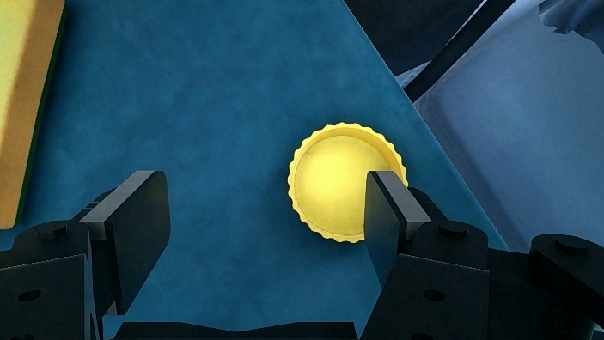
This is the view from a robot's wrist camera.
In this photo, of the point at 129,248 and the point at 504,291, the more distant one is the point at 129,248.
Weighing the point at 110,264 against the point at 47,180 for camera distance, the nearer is the point at 110,264.
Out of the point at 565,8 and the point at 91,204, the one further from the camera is the point at 565,8.
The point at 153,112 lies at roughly 18.8 centimeters from the camera.
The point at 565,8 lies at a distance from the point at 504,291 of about 34.1 centimeters.
